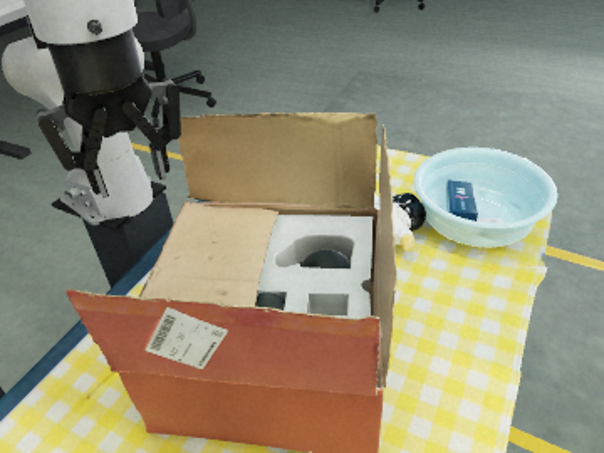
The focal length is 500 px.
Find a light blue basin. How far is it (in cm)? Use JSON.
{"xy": [497, 197], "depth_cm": 106.8}
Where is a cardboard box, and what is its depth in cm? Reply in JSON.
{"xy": [212, 324], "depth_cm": 49.4}
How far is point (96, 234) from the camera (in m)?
1.18
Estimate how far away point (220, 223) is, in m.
0.81
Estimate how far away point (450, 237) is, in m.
0.96
